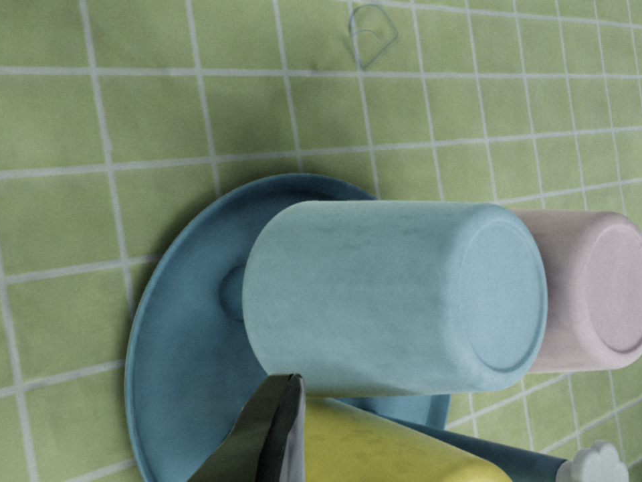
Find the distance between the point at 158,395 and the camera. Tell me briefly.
11.2 inches.
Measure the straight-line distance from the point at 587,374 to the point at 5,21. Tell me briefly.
Close to 15.9 inches.
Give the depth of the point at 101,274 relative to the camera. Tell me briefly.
10.9 inches or so.
